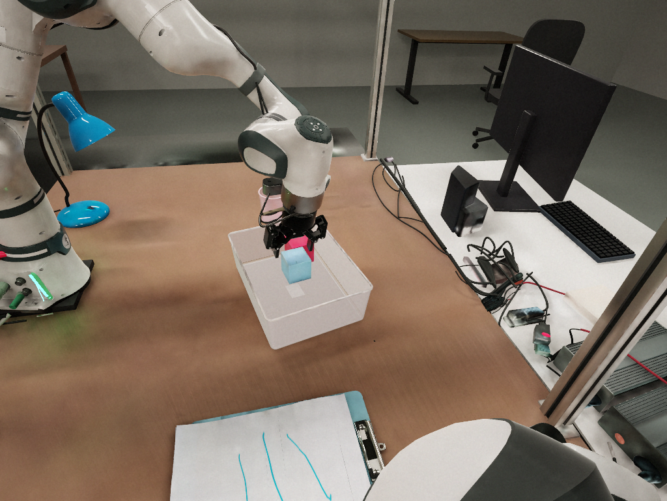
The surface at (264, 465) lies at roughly 61 cm from the camera.
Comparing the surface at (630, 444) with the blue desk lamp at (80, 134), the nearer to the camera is the surface at (630, 444).
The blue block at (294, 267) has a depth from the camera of 93 cm.
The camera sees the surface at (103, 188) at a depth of 130 cm.
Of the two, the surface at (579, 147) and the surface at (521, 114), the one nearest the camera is the surface at (579, 147).
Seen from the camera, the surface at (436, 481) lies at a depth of 13 cm.
